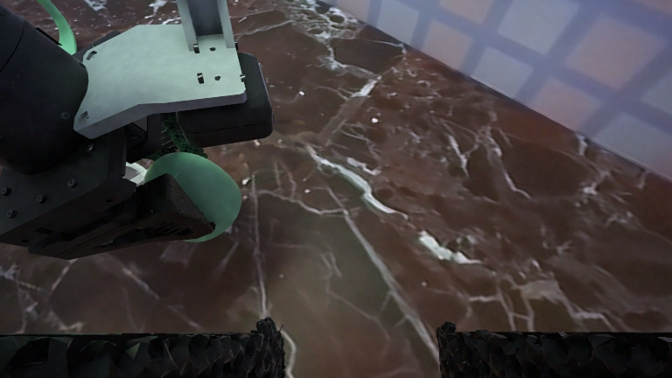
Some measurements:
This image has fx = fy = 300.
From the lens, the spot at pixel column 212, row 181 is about 205 mm away.
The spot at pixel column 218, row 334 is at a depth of 45 mm.
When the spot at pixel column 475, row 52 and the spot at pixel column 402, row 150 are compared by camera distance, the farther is the spot at pixel column 475, row 52.
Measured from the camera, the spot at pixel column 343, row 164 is 309 mm away.
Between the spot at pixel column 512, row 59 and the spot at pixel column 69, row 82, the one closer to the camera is the spot at pixel column 69, row 82.
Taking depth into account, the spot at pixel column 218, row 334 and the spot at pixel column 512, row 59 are 417 mm apart.
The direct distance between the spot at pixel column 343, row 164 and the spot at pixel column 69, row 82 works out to 220 mm.
